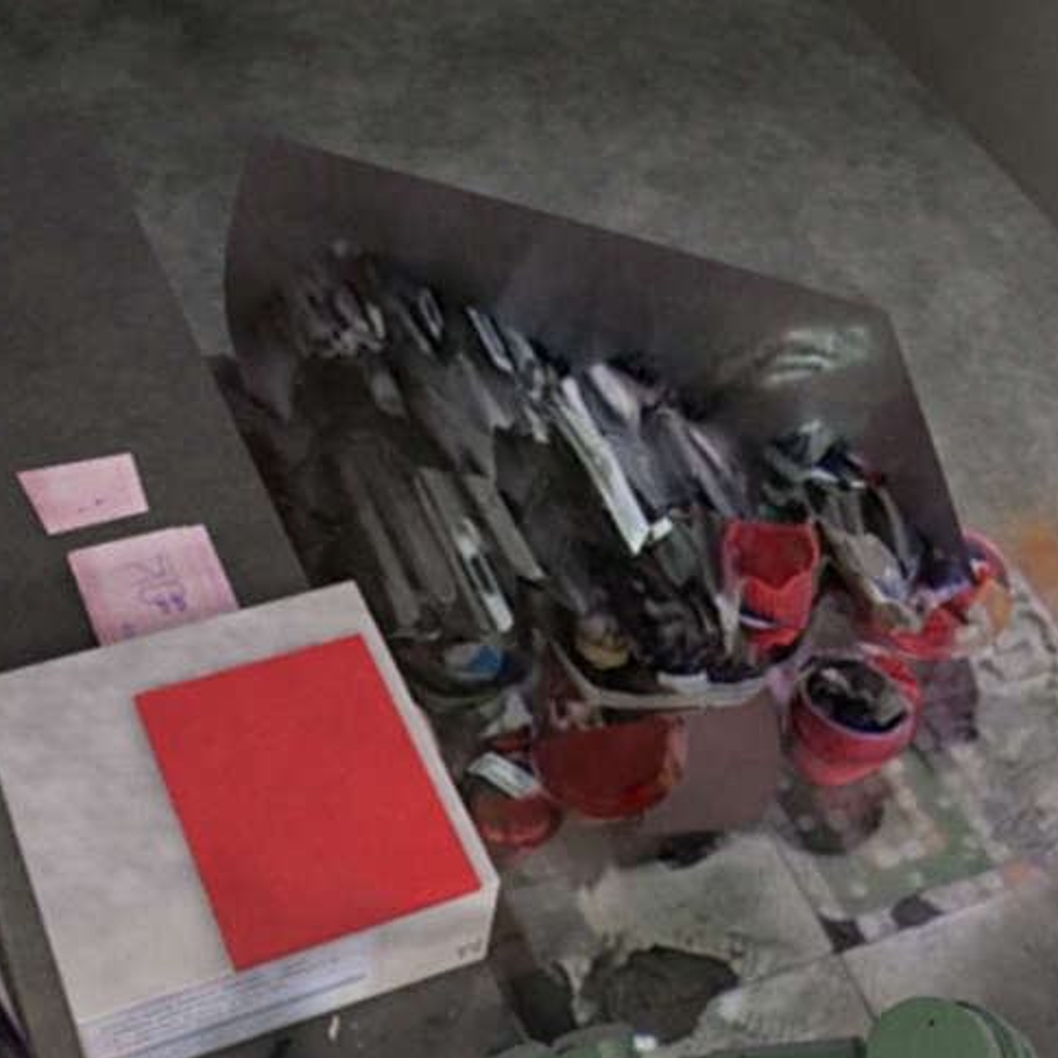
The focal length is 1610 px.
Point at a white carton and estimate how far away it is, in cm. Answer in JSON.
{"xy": [73, 718], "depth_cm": 163.2}
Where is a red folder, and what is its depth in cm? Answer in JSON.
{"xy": [358, 830], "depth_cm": 157.8}
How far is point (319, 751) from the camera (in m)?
1.63
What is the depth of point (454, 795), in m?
1.62
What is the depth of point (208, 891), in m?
1.52
